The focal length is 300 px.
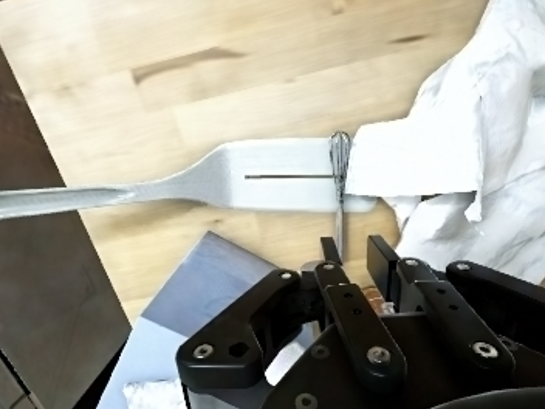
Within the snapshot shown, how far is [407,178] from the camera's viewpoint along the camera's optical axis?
0.710ft

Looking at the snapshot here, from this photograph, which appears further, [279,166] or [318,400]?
[279,166]

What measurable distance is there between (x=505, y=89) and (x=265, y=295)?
0.629ft

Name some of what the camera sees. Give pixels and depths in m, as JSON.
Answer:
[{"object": "slotted kitchen utensil", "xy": [215, 171], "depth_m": 0.262}, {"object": "crumpled white cloth", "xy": [473, 149], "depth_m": 0.185}, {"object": "small whisk", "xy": [338, 237], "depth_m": 0.268}]

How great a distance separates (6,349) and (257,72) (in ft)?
1.526

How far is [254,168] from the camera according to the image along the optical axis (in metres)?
0.265

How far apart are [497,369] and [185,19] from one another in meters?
0.278

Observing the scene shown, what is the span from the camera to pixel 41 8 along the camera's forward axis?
0.252m

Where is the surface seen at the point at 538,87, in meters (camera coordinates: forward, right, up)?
(0.205, 0.184, 0.079)

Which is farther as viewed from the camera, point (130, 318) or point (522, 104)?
point (130, 318)

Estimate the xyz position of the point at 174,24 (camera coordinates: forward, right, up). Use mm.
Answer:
(246, -72, 133)

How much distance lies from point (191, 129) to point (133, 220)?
10.3cm

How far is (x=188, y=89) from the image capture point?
257 mm

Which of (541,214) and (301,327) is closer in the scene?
(301,327)

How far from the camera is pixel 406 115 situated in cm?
24.7

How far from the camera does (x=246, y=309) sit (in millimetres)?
97

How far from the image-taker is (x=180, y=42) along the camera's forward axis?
0.816ft

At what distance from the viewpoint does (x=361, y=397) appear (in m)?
0.063
